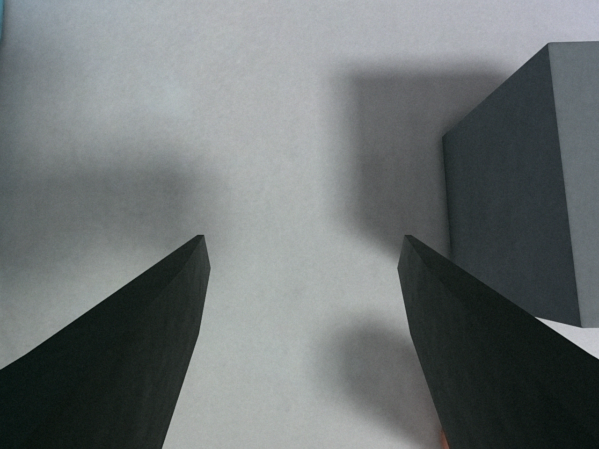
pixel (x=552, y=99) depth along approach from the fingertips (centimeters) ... 5
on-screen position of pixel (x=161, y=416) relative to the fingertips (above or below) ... below
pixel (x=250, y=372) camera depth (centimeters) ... 17
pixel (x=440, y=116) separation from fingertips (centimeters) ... 15
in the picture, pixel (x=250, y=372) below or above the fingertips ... below
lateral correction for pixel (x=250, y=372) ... left
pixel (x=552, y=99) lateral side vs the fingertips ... right
